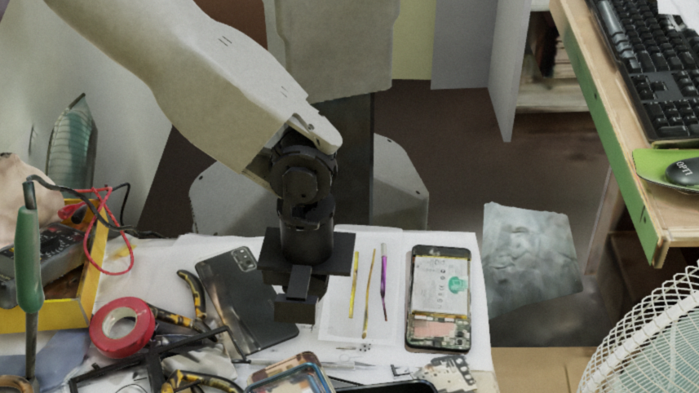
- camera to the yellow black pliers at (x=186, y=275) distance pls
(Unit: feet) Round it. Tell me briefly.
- It's 3 ft away.
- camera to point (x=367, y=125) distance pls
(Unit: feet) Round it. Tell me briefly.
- It's 4 ft away.
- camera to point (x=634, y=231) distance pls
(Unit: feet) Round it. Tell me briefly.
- It's 6 ft away.
